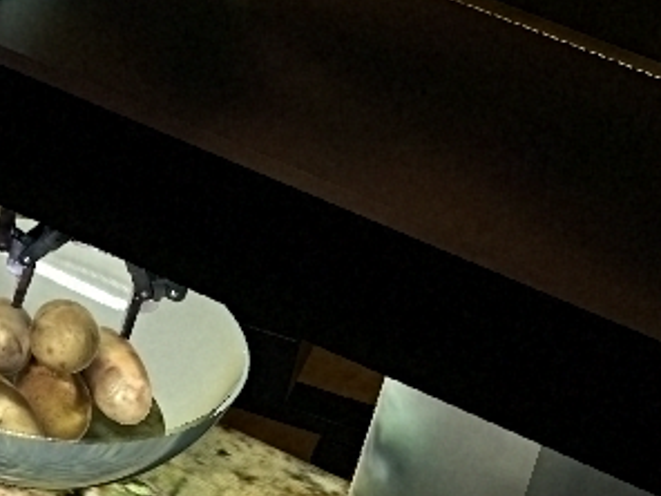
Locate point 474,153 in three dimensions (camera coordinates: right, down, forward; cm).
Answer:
(6.1, -4.0, 100.9)

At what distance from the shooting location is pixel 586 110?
3.541ft

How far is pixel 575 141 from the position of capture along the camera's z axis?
104.5 centimetres

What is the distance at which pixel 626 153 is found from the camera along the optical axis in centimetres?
104.7

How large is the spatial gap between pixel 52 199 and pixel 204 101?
0.284 ft

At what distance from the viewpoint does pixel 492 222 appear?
0.95 metres

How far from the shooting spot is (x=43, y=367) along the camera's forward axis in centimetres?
166.2

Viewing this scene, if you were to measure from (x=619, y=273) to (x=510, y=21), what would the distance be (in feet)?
0.82

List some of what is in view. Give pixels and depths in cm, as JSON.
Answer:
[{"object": "brown potato", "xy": [79, 342], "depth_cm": 162.9}]

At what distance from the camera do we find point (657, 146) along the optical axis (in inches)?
41.79

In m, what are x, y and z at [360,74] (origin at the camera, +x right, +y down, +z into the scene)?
(0.013, -0.077, 1.056)

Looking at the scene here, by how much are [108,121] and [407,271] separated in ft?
0.44

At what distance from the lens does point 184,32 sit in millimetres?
1053

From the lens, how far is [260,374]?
8.741 ft

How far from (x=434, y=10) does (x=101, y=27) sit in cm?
18.7
